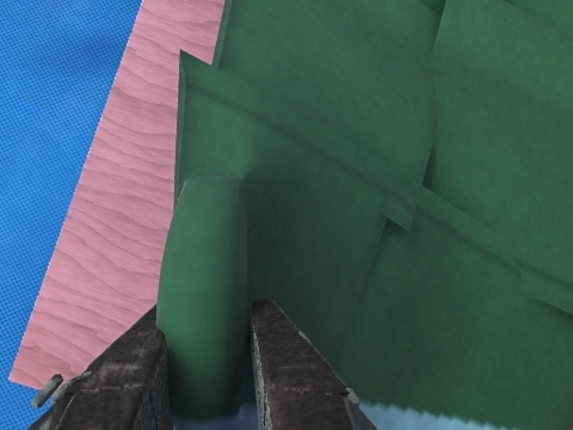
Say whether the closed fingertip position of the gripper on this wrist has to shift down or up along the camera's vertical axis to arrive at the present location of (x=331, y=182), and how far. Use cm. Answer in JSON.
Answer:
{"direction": "up", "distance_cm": 2.2}

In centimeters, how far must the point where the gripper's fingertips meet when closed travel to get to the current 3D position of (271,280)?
1.6

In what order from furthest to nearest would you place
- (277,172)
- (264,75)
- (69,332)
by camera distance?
(69,332) > (264,75) > (277,172)

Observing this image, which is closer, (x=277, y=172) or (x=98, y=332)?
(x=277, y=172)

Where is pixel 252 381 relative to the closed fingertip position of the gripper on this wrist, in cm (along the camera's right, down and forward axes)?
(0.7, 1.4, 0.6)

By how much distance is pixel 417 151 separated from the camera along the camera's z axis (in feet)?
0.593

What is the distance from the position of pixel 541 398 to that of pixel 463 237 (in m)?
0.046

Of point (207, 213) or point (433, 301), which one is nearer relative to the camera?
point (207, 213)

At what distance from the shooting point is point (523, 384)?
18.6 centimetres

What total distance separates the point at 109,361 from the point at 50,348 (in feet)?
0.356

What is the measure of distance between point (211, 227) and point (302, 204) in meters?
0.034

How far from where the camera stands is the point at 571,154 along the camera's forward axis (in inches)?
7.99

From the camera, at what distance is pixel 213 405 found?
0.383 ft

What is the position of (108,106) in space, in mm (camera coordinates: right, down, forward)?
(-52, -31, 218)

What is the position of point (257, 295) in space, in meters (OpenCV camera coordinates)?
(-0.005, 0.014, 0.135)

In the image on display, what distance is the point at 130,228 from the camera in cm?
21.2

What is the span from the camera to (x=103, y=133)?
0.710 ft

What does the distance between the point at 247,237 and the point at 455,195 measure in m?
0.073

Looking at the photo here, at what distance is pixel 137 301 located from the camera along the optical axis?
209mm

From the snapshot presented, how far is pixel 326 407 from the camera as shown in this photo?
0.097 meters

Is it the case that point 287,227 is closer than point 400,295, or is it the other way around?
point 287,227

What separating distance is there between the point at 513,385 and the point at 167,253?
105 millimetres

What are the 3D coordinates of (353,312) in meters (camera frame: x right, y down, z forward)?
(0.014, 0.021, 0.161)

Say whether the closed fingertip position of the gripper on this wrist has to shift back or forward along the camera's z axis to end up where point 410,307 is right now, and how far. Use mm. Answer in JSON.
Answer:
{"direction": "forward", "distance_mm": 43}

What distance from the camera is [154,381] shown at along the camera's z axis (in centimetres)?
10.5

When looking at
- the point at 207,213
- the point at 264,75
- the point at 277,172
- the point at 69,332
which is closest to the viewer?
the point at 207,213

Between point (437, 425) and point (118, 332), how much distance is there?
8.8 centimetres
